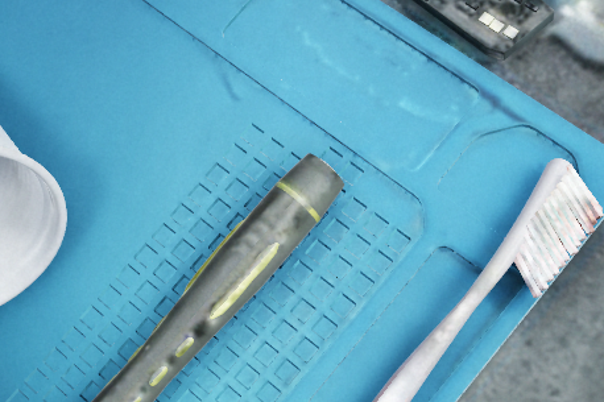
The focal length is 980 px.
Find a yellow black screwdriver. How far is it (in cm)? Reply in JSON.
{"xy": [252, 260], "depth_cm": 26.5}
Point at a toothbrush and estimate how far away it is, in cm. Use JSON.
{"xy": [550, 226], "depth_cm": 25.6}
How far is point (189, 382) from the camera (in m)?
0.275
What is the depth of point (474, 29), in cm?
28.4
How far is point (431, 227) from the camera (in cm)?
27.3
